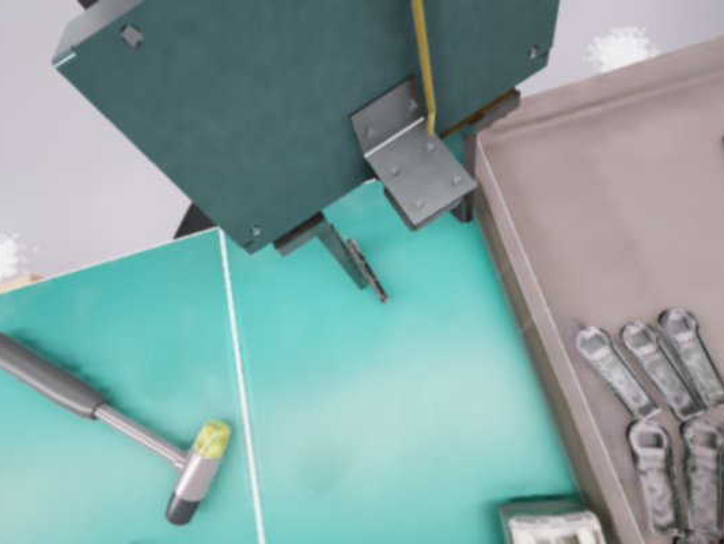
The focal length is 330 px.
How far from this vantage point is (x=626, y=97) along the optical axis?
0.807ft

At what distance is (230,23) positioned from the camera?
8.3 cm

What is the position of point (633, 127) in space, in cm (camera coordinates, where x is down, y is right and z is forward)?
(-10.2, 18.9, 24.5)

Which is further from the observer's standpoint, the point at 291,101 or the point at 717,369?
the point at 717,369

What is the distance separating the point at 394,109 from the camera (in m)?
0.121

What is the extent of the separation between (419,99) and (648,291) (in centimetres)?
19.7

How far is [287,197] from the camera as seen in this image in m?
0.127

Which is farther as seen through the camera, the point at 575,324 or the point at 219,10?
the point at 575,324

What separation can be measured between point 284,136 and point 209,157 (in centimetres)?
2.5

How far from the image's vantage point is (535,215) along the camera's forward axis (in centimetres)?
23.7

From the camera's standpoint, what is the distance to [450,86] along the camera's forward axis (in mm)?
128

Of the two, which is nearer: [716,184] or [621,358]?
[621,358]

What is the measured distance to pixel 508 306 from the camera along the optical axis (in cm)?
23.1

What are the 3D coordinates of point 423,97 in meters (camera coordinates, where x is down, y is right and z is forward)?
(-0.065, 0.022, 0.125)

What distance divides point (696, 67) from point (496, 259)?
0.612ft

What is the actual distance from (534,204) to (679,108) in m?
0.120

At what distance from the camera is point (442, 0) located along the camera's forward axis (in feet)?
0.344
